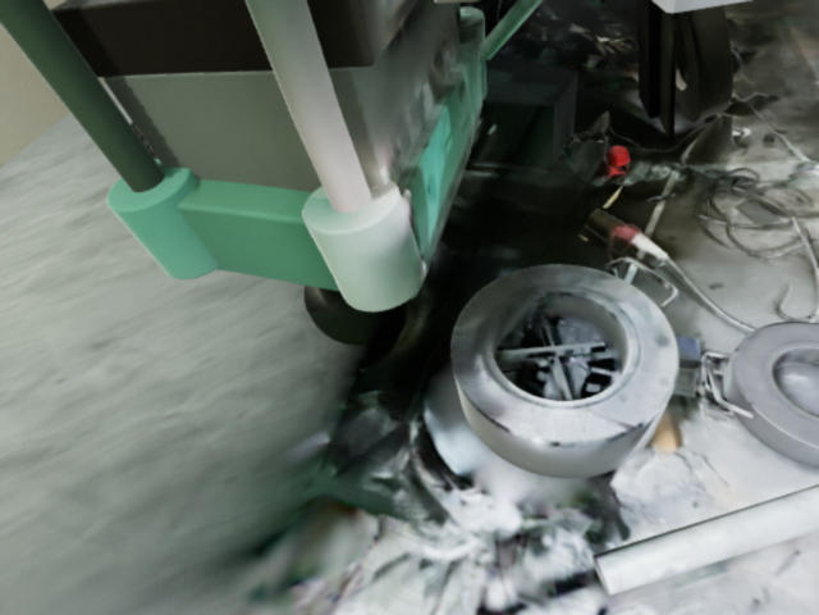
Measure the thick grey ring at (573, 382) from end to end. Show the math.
Physical span ≈ 38.7 cm
Opposite edges: (455, 381), (679, 360)
Span in the image = √((679 − 455)² + (381 − 360)²) = 225 px
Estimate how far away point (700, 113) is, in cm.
129.9
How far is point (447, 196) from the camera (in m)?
0.866
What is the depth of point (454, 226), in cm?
134.7
